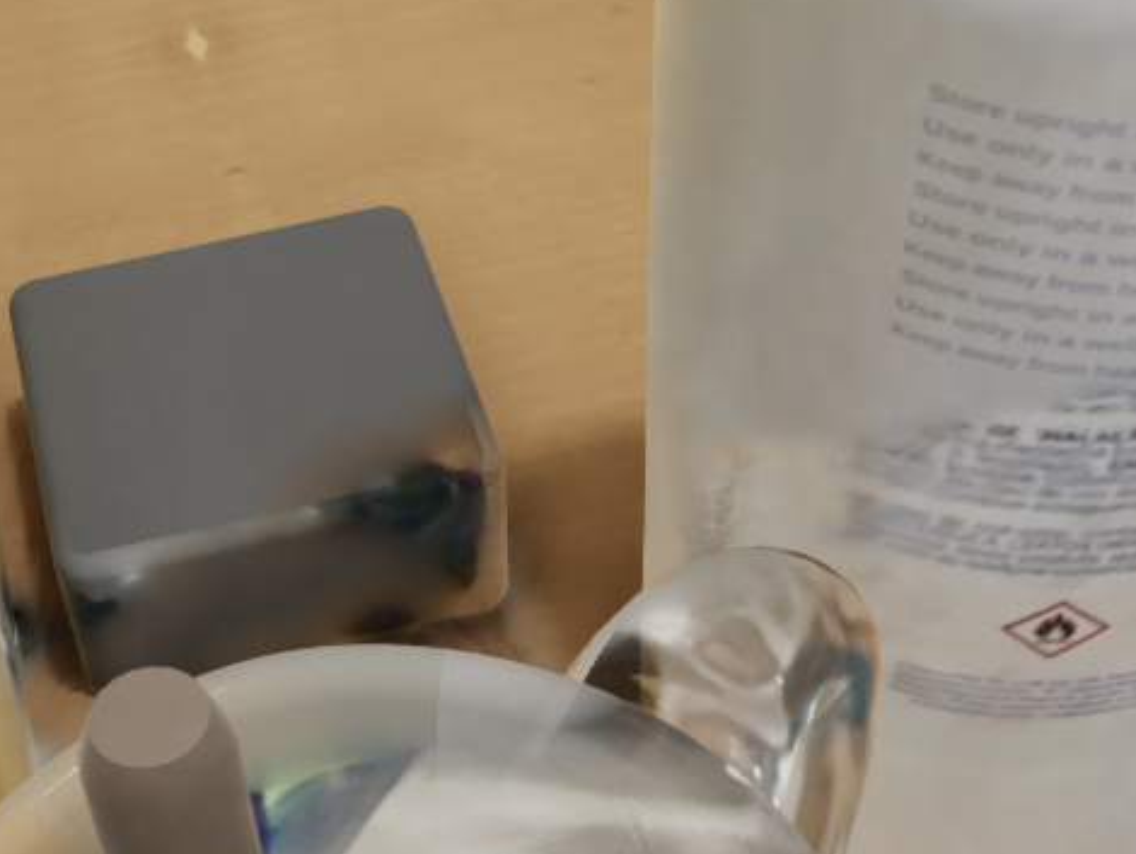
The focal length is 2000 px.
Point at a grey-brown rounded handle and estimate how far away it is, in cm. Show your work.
Pixel: (160, 792)
Edge pixels: (101, 851), (253, 818)
Apparent span = √((253 - 101)² + (851 - 818)²) = 156 px
Real span ≈ 1.0 cm
Distance = focal length × real span / apparent span = 2000 × 1.0 / 156 = 12.8 cm
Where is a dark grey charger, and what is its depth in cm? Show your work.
Pixel: (254, 407)
Edge pixels: (41, 493), (480, 400)
Apparent span = √((480 - 41)² + (493 - 400)²) = 449 px
Real span ≈ 6.7 cm
Distance = focal length × real span / apparent span = 2000 × 6.7 / 449 = 29.8 cm
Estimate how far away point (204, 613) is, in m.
0.298
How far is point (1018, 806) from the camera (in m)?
0.236
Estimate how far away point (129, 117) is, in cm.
40.2
